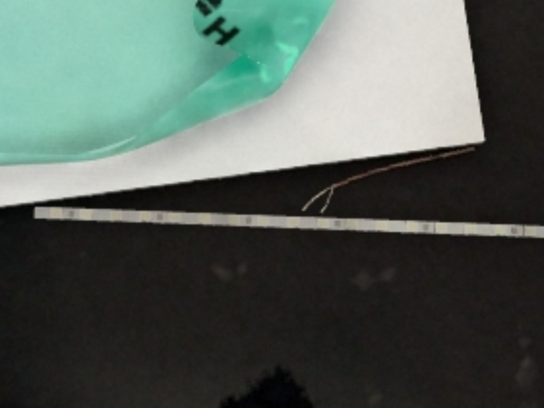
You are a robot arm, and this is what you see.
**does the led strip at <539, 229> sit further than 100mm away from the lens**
yes

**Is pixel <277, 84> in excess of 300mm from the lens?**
no

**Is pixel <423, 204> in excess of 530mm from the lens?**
no

